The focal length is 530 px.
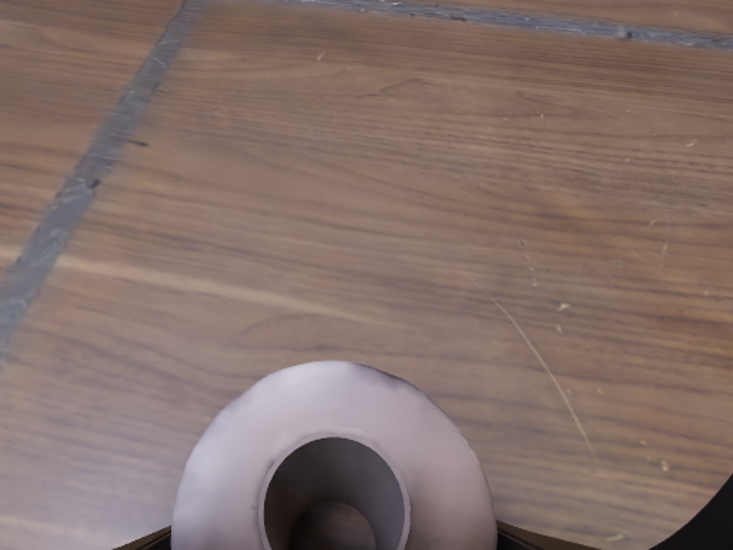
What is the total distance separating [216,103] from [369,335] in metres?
0.17

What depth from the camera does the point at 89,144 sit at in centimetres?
28.6

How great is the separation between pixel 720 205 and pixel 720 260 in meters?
0.04

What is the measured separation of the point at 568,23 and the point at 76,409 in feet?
1.24

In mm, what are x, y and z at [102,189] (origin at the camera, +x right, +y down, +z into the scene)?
(-139, -45, 270)

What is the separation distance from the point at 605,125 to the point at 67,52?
336 mm

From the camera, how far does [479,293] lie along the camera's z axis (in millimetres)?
249

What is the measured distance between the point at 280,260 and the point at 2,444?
136mm

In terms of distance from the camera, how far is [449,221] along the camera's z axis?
0.27 metres

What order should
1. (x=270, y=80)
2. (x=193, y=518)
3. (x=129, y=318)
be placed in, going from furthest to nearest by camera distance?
(x=270, y=80)
(x=129, y=318)
(x=193, y=518)

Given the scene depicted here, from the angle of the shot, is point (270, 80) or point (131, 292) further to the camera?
point (270, 80)

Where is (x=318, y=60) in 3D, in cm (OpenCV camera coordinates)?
(-3.1, -13.8, 33.7)

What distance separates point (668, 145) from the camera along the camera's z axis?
1.017ft

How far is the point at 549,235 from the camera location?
0.886 ft

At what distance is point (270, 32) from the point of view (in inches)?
13.78

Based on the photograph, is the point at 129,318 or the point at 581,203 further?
the point at 581,203

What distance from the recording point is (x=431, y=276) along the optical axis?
0.829 feet

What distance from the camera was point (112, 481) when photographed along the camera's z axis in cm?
19.4

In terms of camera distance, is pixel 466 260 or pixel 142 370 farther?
pixel 466 260

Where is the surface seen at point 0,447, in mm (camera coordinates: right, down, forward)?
(-142, 67, 198)

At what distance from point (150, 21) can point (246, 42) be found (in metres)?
0.07

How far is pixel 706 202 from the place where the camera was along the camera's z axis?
0.945 ft

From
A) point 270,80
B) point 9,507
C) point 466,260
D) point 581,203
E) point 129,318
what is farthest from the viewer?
point 270,80
